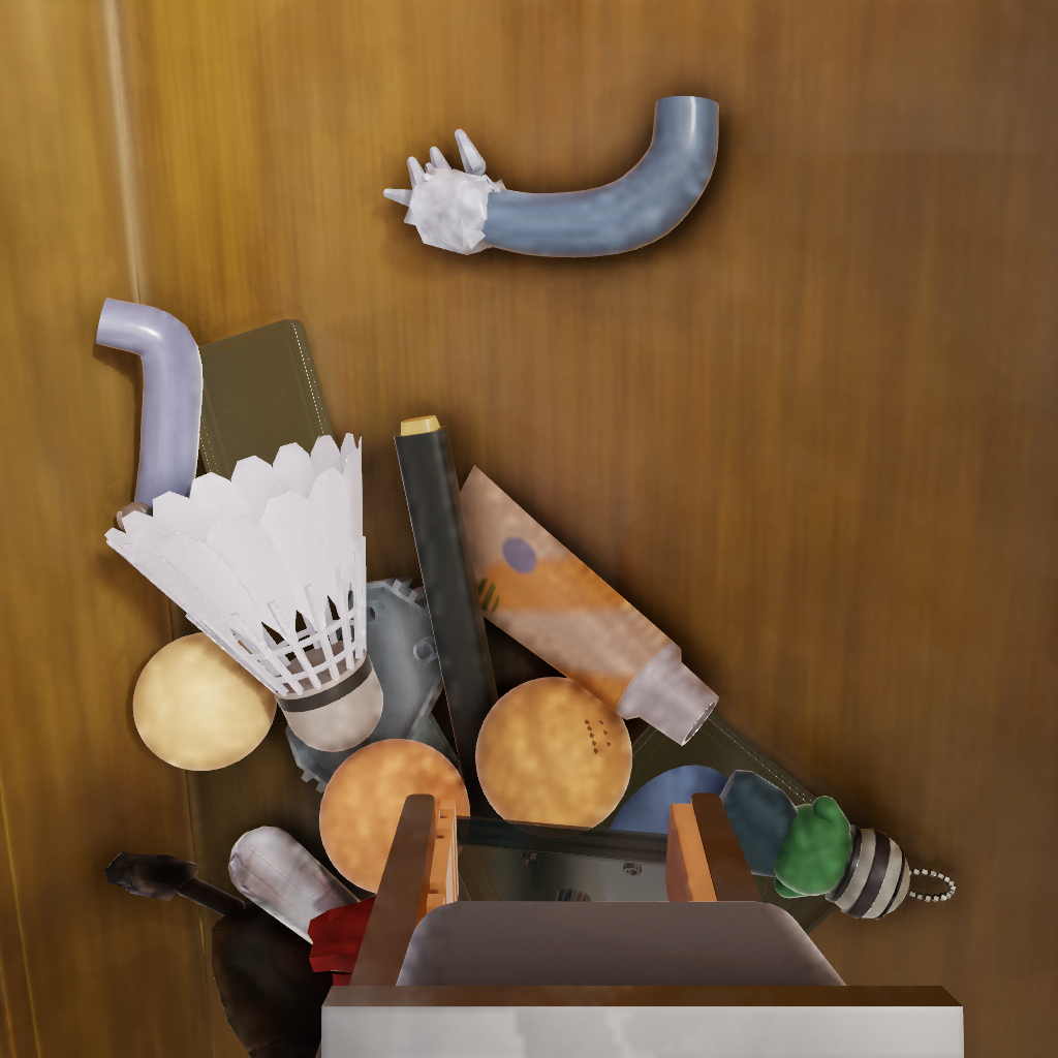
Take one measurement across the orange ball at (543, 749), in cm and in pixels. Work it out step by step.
True size ≈ 3.7 cm
Endpoints: (476, 743), (632, 757)
Size in pixels = √((632 − 476)² + (757 − 743)²) = 157 px
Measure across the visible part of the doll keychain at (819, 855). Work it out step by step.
True size ≈ 4.5 cm
Endpoints: (722, 791), (897, 906)
Size in pixels = √((897 − 722)² + (906 − 791)²) = 209 px
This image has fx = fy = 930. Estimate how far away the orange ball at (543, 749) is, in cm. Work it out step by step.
Distance = focal length × true size ÷ size in pixels = 930 × 3.7 ÷ 157 = 21.9 cm
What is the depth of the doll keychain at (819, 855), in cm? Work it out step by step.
Distance = focal length × true size ÷ size in pixels = 930 × 4.5 ÷ 209 = 20.0 cm
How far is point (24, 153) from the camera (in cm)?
22.9
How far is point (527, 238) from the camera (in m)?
0.210
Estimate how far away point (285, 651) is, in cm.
22.1
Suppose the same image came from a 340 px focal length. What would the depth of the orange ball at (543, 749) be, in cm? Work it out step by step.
Distance = focal length × true size ÷ size in pixels = 340 × 3.7 ÷ 157 = 8.0 cm
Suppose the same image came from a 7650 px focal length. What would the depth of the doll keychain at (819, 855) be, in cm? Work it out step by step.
Distance = focal length × true size ÷ size in pixels = 7650 × 4.5 ÷ 209 = 164.7 cm
